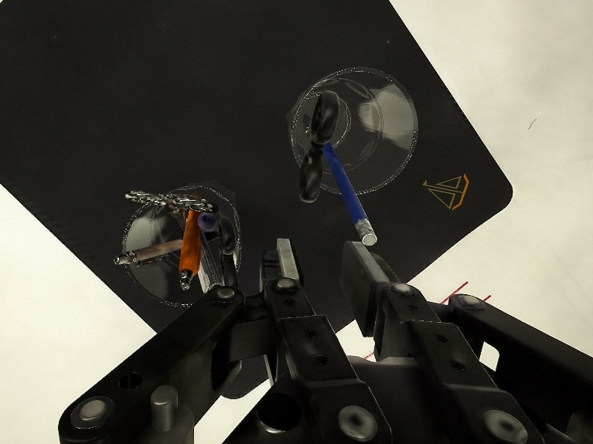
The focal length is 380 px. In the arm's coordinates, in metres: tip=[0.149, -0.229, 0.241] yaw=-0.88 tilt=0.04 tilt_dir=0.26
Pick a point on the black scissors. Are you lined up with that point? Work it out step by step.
Black scissors: at (223, 227)
Going straight down, the gripper lands at: (276, 172)
Offset right in the picture ≈ -0.043 m
Offset up in the picture ≈ -0.003 m
Picture right, in the arm's axes = (cos(yaw), sin(yaw)) = (cos(-0.88), sin(-0.88)) = (0.637, -0.771)
Picture up, in the arm's axes = (-sin(yaw), cos(yaw)) = (0.771, 0.637)
Move = offset right × picture right + offset up × picture up = -0.043 × (0.637, -0.771) + (-0.003) × (0.771, 0.637) = (-0.030, 0.031) m
New position = tip + move = (0.149, -0.229) + (-0.030, 0.031) = (0.119, -0.198) m
Length of the move = √((-0.030)² + 0.031²) = 0.043 m
Lined up (within 0.02 m)? 0.043 ≥ 0.02, so no
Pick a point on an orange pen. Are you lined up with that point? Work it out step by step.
Orange pen: at (189, 252)
Going straight down, the gripper lands at: (276, 172)
Offset right in the picture ≈ -0.066 m
Offset up in the picture ≈ -0.033 m
Picture right, in the arm's axes = (cos(yaw), sin(yaw)) = (cos(-0.88), sin(-0.88)) = (0.637, -0.771)
Picture up, in the arm's axes = (-sin(yaw), cos(yaw)) = (0.771, 0.637)
Move = offset right × picture right + offset up × picture up = -0.066 × (0.637, -0.771) + (-0.033) × (0.771, 0.637) = (-0.067, 0.030) m
New position = tip + move = (0.149, -0.229) + (-0.067, 0.030) = (0.082, -0.199) m
Length of the move = √((-0.067)² + 0.030²) = 0.073 m
Lined up (within 0.02 m)? 0.073 ≥ 0.02, so no
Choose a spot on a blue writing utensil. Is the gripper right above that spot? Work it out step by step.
Blue writing utensil: at (358, 220)
Going straight down, the gripper lands at: (276, 172)
Offset right in the picture ≈ 0.028 m
Offset up in the picture ≈ 0.008 m (measured in the arm's xy plane; from this camera angle, the point appears below the landing spot)
Picture right, in the arm's axes = (cos(yaw), sin(yaw)) = (cos(-0.88), sin(-0.88)) = (0.637, -0.771)
Picture up, in the arm's axes = (-sin(yaw), cos(yaw)) = (0.771, 0.637)
Move = offset right × picture right + offset up × picture up = 0.028 × (0.637, -0.771) + 0.008 × (0.771, 0.637) = (0.024, -0.016) m
New position = tip + move = (0.149, -0.229) + (0.024, -0.016) = (0.173, -0.245) m
Length of the move = √(0.024² + (-0.016)²) = 0.029 m
Lined up (within 0.02 m)? 0.029 ≥ 0.02, so no
